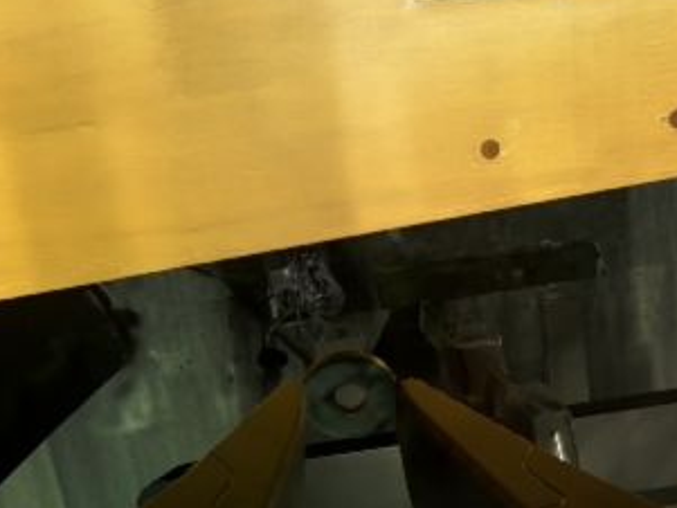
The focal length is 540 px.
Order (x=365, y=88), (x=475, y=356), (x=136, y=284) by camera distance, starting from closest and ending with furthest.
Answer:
1. (x=365, y=88)
2. (x=475, y=356)
3. (x=136, y=284)

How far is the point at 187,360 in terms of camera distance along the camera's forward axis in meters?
1.114

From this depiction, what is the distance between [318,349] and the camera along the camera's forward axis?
112.4 cm

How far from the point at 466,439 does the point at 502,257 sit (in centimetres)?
99.3

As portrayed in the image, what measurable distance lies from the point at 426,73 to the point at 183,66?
0.327 ft

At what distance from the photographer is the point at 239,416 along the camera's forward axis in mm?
1134

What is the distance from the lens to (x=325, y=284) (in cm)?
102.5

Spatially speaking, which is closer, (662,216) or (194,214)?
(194,214)

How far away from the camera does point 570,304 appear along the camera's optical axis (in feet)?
3.393

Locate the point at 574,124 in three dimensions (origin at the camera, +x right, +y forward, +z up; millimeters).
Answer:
(99, 232, 54)

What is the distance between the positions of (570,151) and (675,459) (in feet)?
0.552

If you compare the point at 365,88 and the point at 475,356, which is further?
the point at 475,356

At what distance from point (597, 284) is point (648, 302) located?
11.9 centimetres

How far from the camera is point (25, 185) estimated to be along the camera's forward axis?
0.733 feet

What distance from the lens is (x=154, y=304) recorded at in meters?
1.095

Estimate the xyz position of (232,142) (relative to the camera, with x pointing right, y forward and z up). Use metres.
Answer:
(-0.044, 0.226, 0.046)

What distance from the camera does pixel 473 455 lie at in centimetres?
7.1
